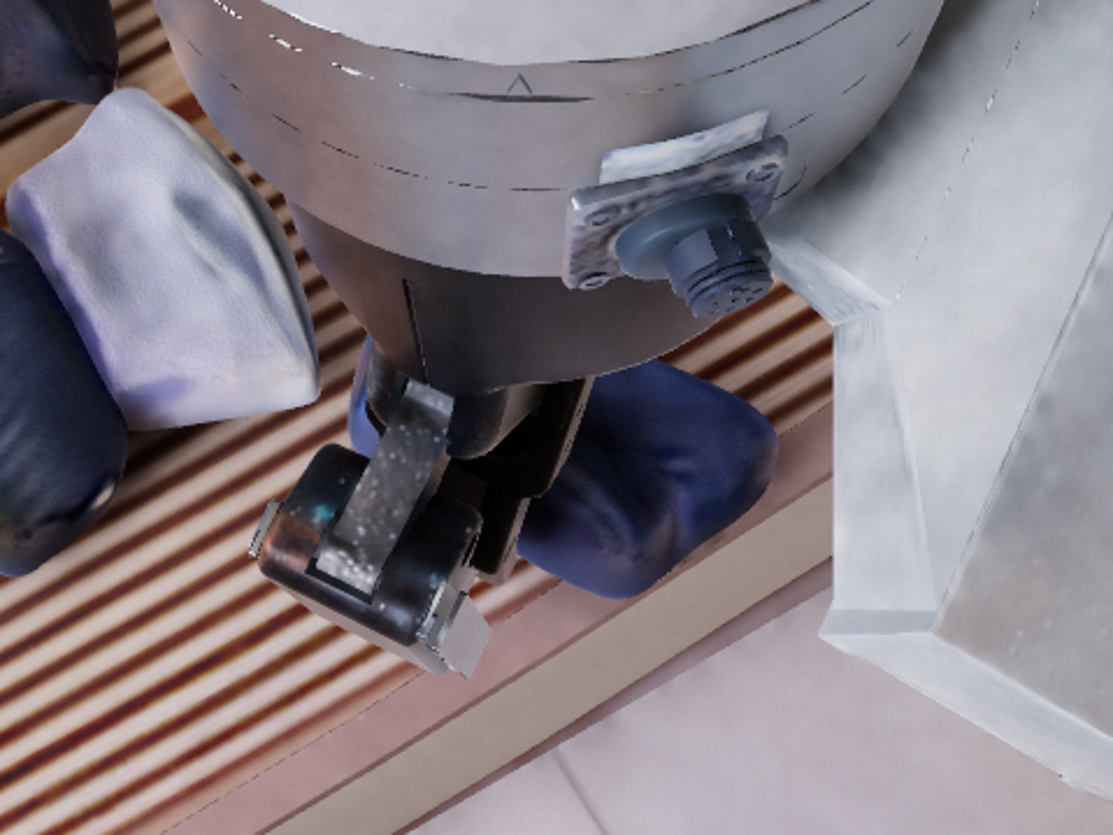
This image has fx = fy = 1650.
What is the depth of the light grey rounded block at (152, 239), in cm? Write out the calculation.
Actual size ≈ 8.1 cm
Edge pixels: (84, 123), (256, 413)
Size in the image = √((256 − 84)² + (413 − 123)²) = 337 px
Distance from the camera = focal length × actual size ÷ size in the image = 1650 × 8.1 ÷ 337 = 39.7 cm
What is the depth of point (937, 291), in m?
0.16
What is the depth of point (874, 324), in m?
0.17
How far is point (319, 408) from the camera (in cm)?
39.2
